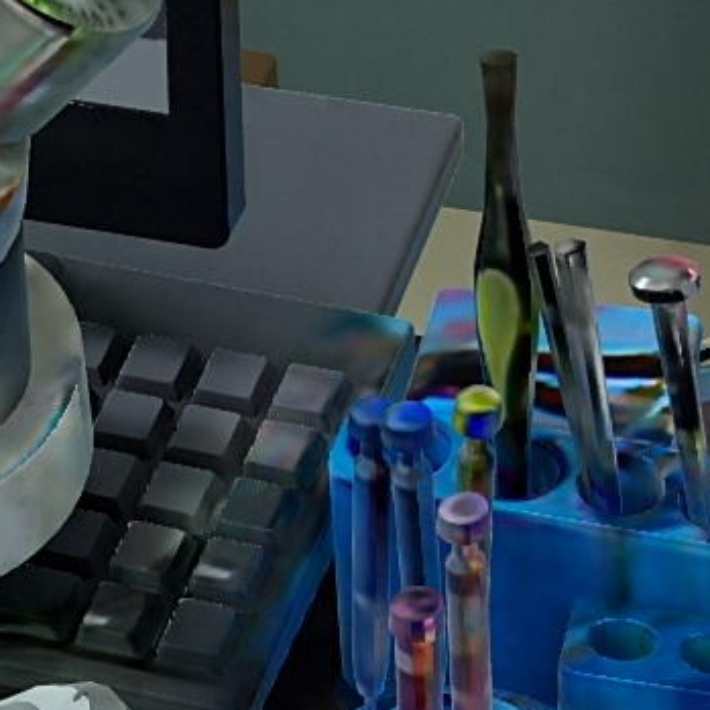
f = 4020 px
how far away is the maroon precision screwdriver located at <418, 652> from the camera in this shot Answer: Around 79.1 cm.
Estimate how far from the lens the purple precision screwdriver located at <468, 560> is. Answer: Around 79.8 cm.
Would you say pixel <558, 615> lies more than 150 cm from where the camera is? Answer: No.
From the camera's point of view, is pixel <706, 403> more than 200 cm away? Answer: No.
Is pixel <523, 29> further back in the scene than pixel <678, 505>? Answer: Yes.
